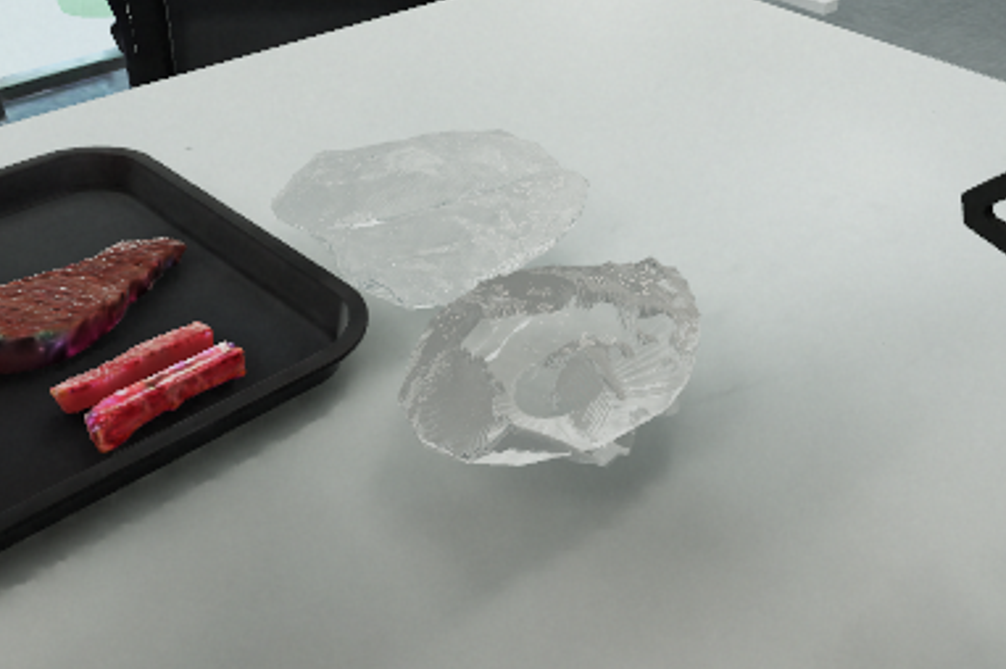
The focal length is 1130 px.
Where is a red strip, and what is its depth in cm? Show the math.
Position in the image: (106, 438)
Endpoints: (89, 434), (241, 349)
Size in pixels = sqrt((241 - 89)^2 + (434 - 349)^2) = 174 px
True size: about 8.4 cm
Distance = focal length * true size / size in pixels = 1130 * 8.4 / 174 = 54.6 cm
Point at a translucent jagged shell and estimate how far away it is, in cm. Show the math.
Position in the image: (607, 343)
Endpoints: (408, 360), (694, 360)
Size in pixels = 694 - 408 = 286 px
True size: about 13.9 cm
Distance = focal length * true size / size in pixels = 1130 * 13.9 / 286 = 54.9 cm
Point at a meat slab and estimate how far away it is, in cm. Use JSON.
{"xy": [1, 335], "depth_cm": 57.3}
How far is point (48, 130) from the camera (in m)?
0.814
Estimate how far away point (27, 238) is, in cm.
68.9
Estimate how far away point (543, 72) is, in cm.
92.8
